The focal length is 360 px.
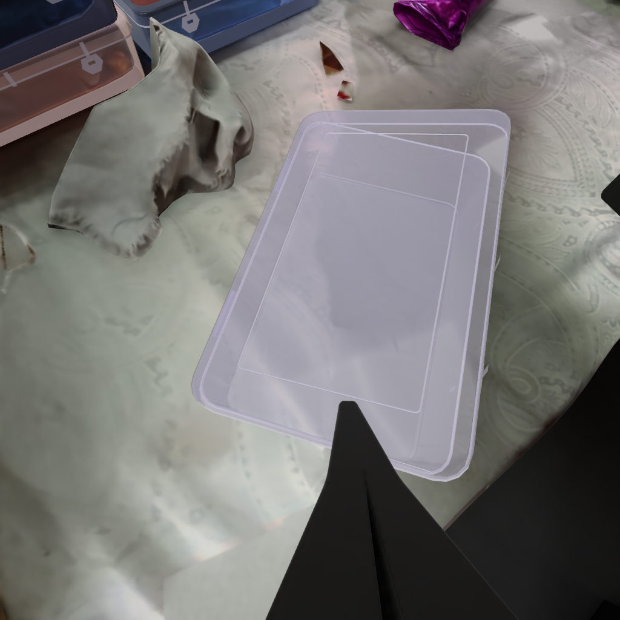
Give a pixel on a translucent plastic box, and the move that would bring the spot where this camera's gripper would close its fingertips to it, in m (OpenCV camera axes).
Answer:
[328, 303], offset (-0.004, -0.035, 0.026)

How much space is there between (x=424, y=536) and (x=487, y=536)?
1.234 ft

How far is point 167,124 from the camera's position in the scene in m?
0.187

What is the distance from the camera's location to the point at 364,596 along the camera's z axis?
5.2 centimetres

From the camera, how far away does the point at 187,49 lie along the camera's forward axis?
0.606 feet

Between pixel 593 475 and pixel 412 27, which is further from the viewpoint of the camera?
pixel 593 475

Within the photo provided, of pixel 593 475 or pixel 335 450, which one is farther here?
pixel 593 475

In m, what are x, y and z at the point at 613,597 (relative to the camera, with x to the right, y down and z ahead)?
(0.283, 0.269, 0.332)

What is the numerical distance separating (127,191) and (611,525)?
514 millimetres

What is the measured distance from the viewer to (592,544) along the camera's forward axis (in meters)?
0.349

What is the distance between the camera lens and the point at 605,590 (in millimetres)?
334

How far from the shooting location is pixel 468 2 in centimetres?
27.1

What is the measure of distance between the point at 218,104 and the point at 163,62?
0.109ft

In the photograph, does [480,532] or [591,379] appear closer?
[480,532]

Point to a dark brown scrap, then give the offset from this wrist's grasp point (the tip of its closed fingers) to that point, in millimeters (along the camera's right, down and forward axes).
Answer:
(332, 61), offset (5, -220, 157)

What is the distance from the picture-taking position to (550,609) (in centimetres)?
32.8

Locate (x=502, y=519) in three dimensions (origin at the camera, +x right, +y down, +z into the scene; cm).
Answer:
(19.3, 20.9, 35.6)

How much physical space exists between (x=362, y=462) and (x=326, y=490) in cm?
1.2

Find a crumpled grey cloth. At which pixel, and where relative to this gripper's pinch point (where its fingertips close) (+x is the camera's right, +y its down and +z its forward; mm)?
(113, 160), offset (-118, -114, 82)

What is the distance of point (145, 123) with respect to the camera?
0.190 meters
